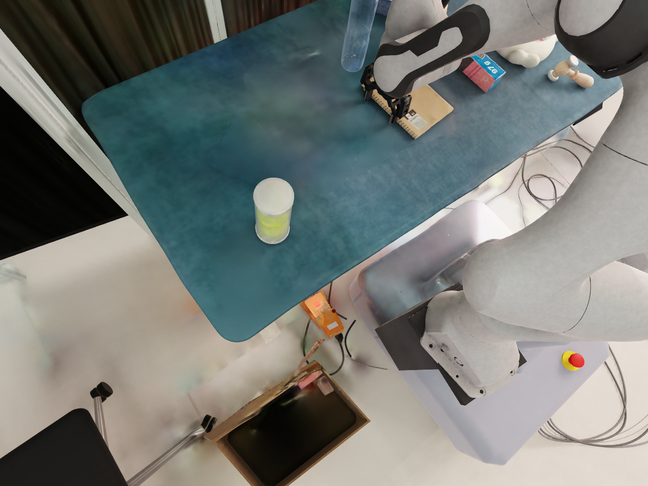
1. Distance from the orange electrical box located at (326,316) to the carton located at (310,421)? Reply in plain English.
Roughly 0.496 m.
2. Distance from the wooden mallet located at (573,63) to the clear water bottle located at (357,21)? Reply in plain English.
Roughly 0.618 m.
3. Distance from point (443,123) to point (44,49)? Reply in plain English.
Roughly 0.933 m.
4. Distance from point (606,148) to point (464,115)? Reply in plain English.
Roughly 0.684 m.
